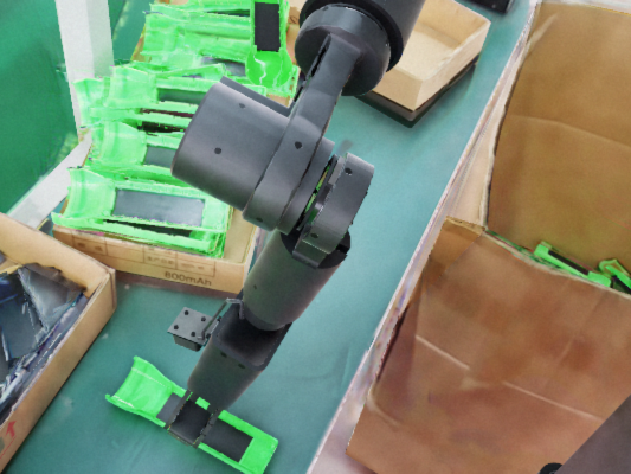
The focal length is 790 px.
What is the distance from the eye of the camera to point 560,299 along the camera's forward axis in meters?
0.964

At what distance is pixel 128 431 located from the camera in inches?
30.50

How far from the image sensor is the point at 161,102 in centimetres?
81.9

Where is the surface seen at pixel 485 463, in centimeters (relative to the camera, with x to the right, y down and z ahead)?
(28.6, 38.1, 133.0)

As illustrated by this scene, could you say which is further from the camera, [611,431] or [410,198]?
[410,198]

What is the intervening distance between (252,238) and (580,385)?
1.732 ft

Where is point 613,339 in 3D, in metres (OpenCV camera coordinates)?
(0.370, 0.127, 0.982)

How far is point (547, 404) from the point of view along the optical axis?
3.743 feet

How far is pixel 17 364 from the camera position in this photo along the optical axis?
0.771m

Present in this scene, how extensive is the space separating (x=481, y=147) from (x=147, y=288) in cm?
53.7

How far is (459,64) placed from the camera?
3.744ft

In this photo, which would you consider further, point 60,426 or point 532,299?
point 532,299

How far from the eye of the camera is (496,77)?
46.86 inches

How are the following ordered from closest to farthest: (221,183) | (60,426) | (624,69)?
(221,183) < (60,426) < (624,69)

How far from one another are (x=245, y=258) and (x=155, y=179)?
0.138m

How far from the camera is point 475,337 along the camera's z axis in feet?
3.607

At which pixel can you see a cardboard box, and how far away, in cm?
(5, 232), 83.3 cm

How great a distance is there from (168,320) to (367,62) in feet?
1.512

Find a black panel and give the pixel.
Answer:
(263, 37)

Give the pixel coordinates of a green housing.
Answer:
[139,384]
